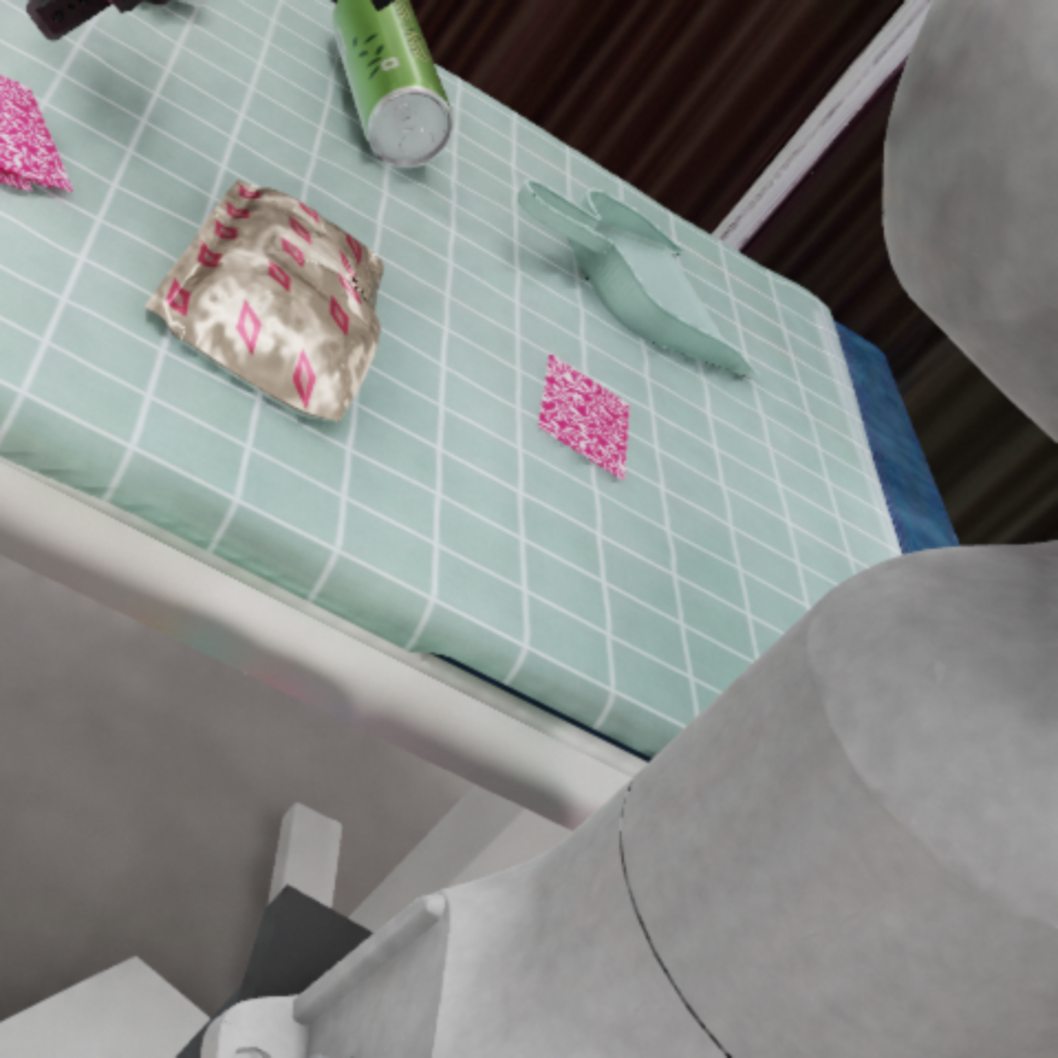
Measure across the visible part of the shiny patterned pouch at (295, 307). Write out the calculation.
Physical span ≈ 9.9 cm
Opposite edges: (191, 241), (373, 356)
Span in the image = √((373 − 191)² + (356 − 241)²) = 215 px
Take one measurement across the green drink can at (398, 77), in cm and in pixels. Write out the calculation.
Physical span ≈ 5.3 cm
Opposite edges: (352, 91), (435, 66)
Span in the image = √((435 − 352)² + (91 − 66)²) = 87 px
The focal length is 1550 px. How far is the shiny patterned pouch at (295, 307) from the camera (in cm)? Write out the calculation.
Depth = focal length × physical span ÷ span in the image = 1550 × 9.9 ÷ 215 = 71.4 cm
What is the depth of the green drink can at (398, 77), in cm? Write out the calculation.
Depth = focal length × physical span ÷ span in the image = 1550 × 5.3 ÷ 87 = 94.4 cm
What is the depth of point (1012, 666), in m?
0.306
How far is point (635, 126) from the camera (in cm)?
138.6
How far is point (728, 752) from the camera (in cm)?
33.8
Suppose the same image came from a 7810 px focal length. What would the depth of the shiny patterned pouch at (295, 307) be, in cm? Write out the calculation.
Depth = focal length × physical span ÷ span in the image = 7810 × 9.9 ÷ 215 = 359.6 cm
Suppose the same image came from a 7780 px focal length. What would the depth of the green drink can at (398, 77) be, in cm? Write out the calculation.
Depth = focal length × physical span ÷ span in the image = 7780 × 5.3 ÷ 87 = 474.0 cm
